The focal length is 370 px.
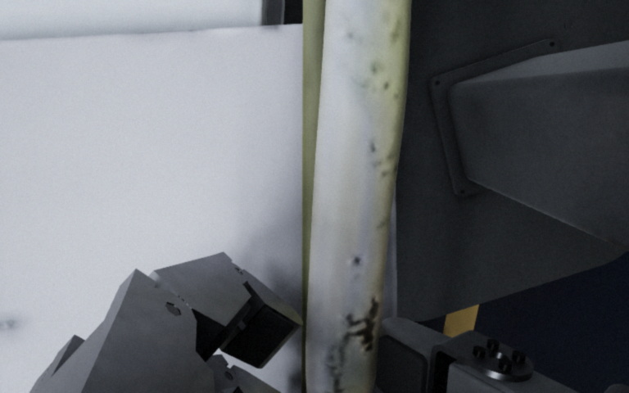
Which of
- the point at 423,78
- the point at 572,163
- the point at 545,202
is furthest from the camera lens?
the point at 423,78

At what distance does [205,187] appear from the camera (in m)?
0.153

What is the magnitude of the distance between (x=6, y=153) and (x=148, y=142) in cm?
5.5

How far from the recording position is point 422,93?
1.705 feet

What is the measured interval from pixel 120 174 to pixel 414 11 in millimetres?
467

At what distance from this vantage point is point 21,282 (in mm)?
159

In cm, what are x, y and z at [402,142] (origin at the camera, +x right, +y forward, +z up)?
(12.7, 53.5, 7.8)

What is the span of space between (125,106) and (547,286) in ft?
4.048

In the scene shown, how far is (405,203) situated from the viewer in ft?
1.833

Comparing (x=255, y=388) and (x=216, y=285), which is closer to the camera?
(x=216, y=285)

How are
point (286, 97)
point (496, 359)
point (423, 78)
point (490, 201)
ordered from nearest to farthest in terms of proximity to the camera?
point (496, 359)
point (286, 97)
point (423, 78)
point (490, 201)

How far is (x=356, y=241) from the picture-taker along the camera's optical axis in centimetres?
13.1

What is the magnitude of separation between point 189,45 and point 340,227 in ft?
0.288

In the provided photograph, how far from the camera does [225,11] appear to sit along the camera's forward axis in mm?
150

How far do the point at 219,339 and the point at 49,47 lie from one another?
0.124 m

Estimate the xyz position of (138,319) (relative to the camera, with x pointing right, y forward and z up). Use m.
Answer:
(-0.031, 0.066, -0.022)

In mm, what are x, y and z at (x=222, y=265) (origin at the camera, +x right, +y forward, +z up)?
(-31, 126, -23)

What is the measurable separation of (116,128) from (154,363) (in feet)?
0.369

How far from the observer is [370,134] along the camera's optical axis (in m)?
0.121

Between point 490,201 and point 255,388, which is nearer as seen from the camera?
point 255,388

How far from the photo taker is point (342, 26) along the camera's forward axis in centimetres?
11.5

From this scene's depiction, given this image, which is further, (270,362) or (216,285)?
(270,362)

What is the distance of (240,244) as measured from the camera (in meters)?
0.160
